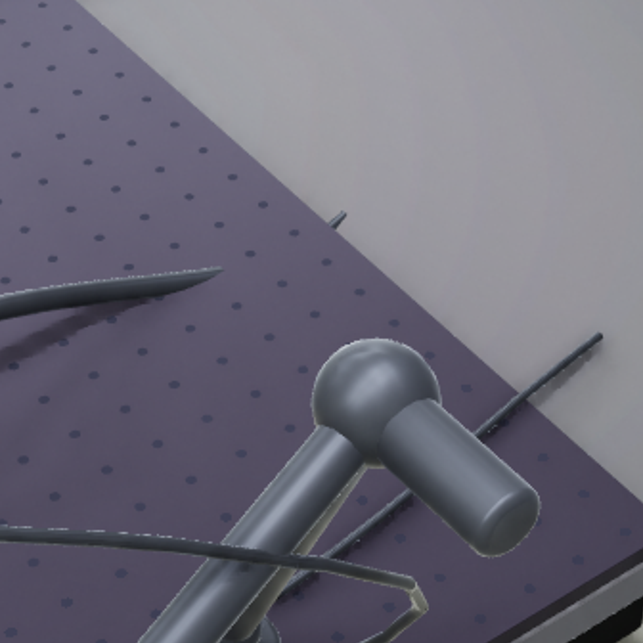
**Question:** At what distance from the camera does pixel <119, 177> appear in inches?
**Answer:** 50 in.

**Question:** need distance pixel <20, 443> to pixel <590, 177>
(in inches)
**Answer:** 15 in.

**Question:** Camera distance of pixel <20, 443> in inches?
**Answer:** 44 in.

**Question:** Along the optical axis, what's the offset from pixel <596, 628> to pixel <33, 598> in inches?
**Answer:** -37 in.

